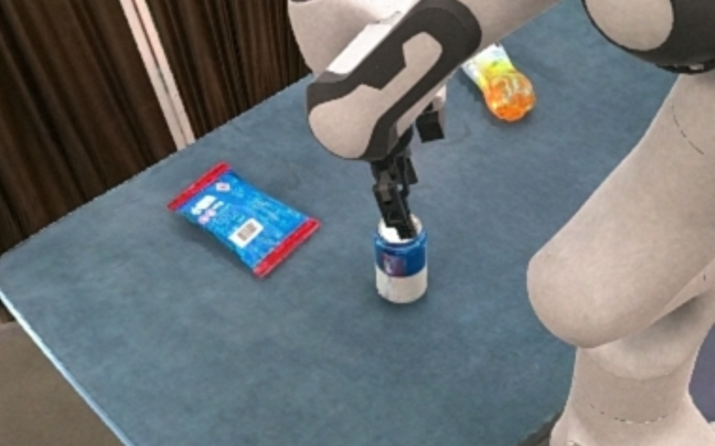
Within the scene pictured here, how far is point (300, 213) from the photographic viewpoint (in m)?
1.550

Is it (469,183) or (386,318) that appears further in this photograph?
(469,183)

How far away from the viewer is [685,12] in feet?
2.324

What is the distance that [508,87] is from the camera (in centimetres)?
164.1

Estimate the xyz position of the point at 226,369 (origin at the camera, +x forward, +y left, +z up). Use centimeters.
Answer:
(137.9, 16.1, -18.1)

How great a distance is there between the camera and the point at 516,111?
65.41 inches

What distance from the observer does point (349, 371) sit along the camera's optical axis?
1.369m

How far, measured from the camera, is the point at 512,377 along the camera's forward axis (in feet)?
4.438

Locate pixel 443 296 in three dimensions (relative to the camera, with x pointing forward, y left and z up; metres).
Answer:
(1.447, -0.109, -0.094)

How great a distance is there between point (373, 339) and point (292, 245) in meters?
0.192

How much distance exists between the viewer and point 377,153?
106.4 cm

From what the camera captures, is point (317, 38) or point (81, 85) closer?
point (317, 38)

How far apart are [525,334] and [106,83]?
88.7 cm

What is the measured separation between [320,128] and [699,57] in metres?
0.408

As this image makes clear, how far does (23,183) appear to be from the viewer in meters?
1.963

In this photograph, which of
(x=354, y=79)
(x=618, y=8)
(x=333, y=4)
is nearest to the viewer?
(x=618, y=8)

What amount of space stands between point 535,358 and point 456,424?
0.136 meters
